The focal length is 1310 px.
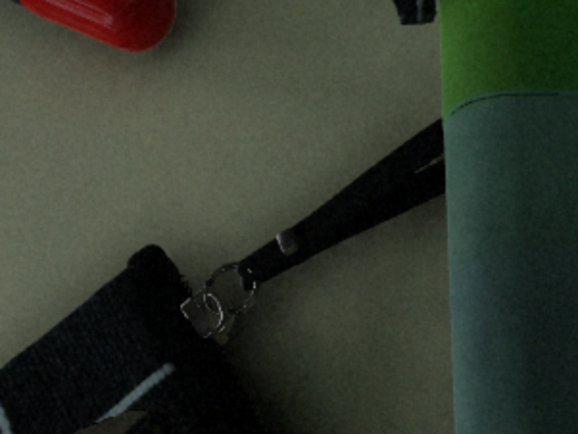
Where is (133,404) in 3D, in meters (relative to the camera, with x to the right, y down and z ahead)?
(-0.027, 0.033, 0.228)

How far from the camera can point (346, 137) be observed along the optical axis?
0.249 metres

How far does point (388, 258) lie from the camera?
234 mm

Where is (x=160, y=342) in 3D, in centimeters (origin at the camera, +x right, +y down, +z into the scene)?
(-2.3, 2.2, 23.3)

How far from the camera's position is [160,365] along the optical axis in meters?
0.230

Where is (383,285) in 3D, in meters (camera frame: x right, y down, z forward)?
(0.017, 0.012, 0.233)

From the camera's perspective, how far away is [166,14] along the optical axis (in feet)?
0.879

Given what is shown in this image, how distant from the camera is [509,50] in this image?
133 mm

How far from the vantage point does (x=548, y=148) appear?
0.129 meters

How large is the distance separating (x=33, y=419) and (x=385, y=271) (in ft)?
0.225

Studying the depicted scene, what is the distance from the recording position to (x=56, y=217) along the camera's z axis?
0.274 metres

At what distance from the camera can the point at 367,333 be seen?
0.756 feet

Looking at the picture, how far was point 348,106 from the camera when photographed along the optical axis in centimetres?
25.1
